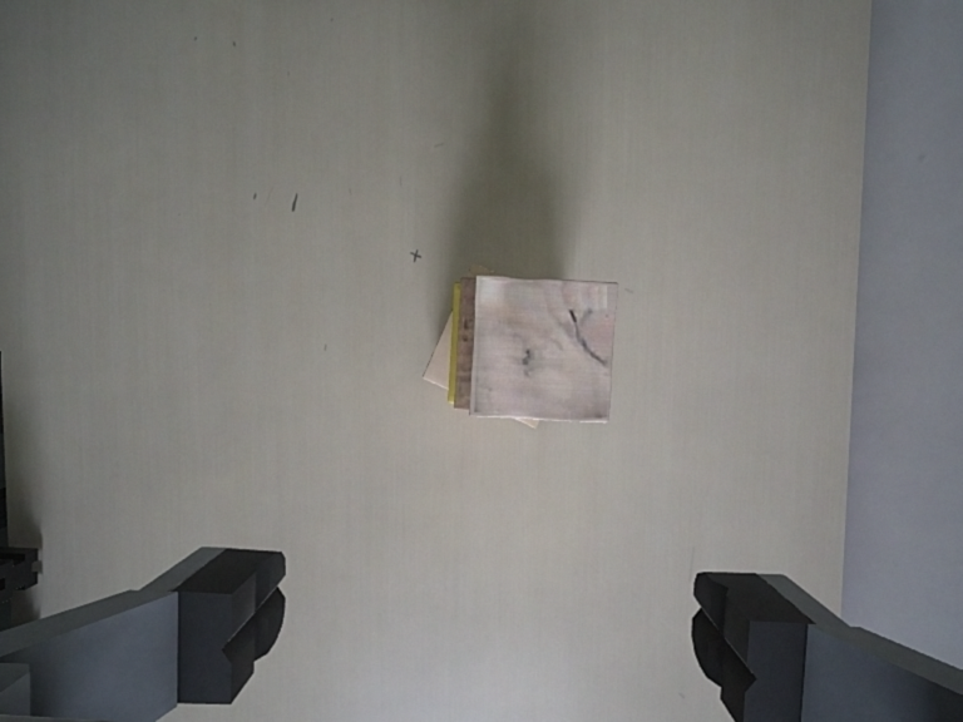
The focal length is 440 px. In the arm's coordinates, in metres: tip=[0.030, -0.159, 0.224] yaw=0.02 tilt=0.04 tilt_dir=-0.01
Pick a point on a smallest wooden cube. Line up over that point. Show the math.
Smallest wooden cube: pixel (558, 339)
Going straight down, the gripper lands at: (479, 400)
Gap right in the picture ≈ 0.019 m
Gap up in the picture ≈ 0.050 m
Picture right, in the arm's axes = (cos(yaw), sin(yaw)) = (cos(0.02), sin(0.02)) = (1.000, 0.020)
Picture up, in the arm's axes = (-sin(yaw), cos(yaw)) = (-0.020, 1.000)
Move = gap right · picture right + gap up · picture up = 0.019 · (1.000, 0.020) + 0.050 · (-0.020, 1.000) = (0.018, 0.050) m
New position = tip + move = (0.030, -0.159) + (0.018, 0.050) = (0.048, -0.109) m
Length of the move = √(0.018² + 0.050²) = 0.053 m
Lined up before moving (within 0.02 m)? 0.053 ≥ 0.02, so no
